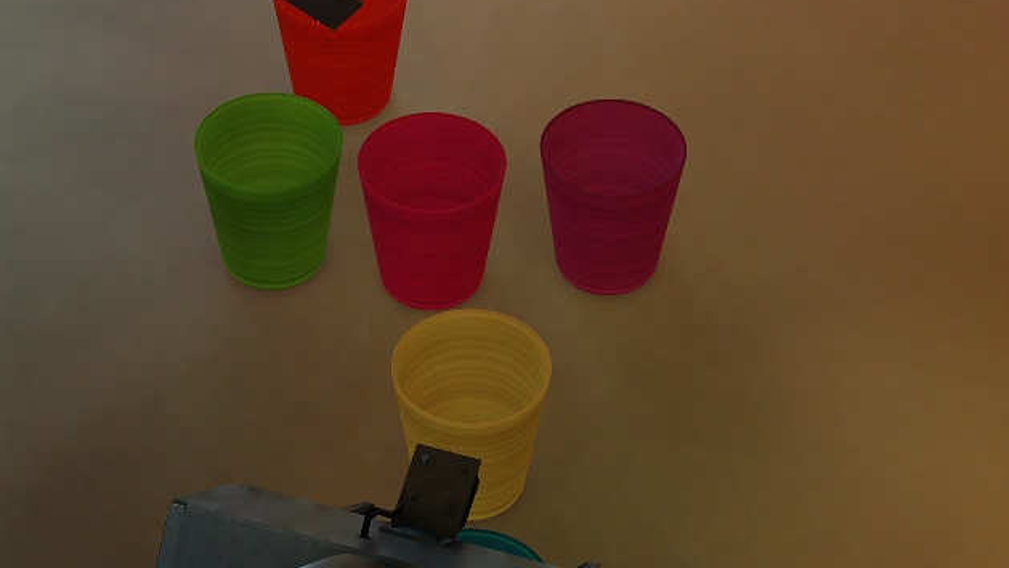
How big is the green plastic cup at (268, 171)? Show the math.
True size ≈ 10.3 cm
Endpoints: (268, 93), (268, 290)
Size in pixels = 290 − 93 = 197 px
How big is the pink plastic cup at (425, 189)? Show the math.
True size ≈ 10.1 cm
Endpoints: (402, 303), (442, 112)
Size in pixels = √((442 − 402)² + (303 − 112)²) = 195 px
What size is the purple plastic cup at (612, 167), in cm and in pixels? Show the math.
True size ≈ 10.2 cm
Endpoints: (612, 99), (612, 294)
Size in pixels = 294 − 99 = 195 px
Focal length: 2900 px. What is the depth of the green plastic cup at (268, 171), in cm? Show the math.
Distance = focal length × true size / size in pixels = 2900 × 10.3 / 197 = 151.6 cm
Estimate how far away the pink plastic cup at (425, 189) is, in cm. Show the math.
Distance = focal length × true size / size in pixels = 2900 × 10.1 / 195 = 150.2 cm
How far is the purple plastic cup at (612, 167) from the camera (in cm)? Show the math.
Distance = focal length × true size / size in pixels = 2900 × 10.2 / 195 = 151.7 cm
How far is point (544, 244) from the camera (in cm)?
154.9
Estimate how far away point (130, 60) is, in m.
1.645
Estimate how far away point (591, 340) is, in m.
1.498
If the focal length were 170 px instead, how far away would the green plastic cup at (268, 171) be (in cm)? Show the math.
Distance = focal length × true size / size in pixels = 170 × 10.3 / 197 = 8.9 cm
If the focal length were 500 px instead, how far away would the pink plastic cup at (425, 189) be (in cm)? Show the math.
Distance = focal length × true size / size in pixels = 500 × 10.1 / 195 = 25.9 cm
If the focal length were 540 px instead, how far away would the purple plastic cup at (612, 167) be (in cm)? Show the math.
Distance = focal length × true size / size in pixels = 540 × 10.2 / 195 = 28.2 cm
